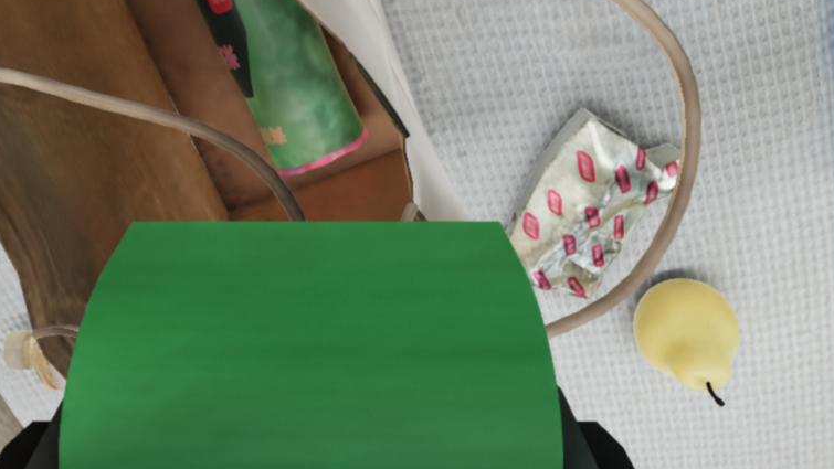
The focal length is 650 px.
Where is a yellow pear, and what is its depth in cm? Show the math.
Position in the image: (705, 327)
Edges: (668, 375), (717, 291)
Size in pixels = sqrt((717 - 668)^2 + (375 - 291)^2) = 97 px
Physical size: about 7.4 cm
Distance from the camera = focal length * physical size / size in pixels = 650 * 7.4 / 97 = 49.6 cm
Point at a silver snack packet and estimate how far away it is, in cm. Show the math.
Position in the image: (565, 215)
Edges: (537, 164), (628, 235)
Size in pixels = sqrt((628 - 537)^2 + (235 - 164)^2) = 115 px
Physical size: about 8.8 cm
Distance from the camera = focal length * physical size / size in pixels = 650 * 8.8 / 115 = 49.7 cm
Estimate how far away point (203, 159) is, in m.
0.49
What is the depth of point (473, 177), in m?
0.50
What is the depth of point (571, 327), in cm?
14.7
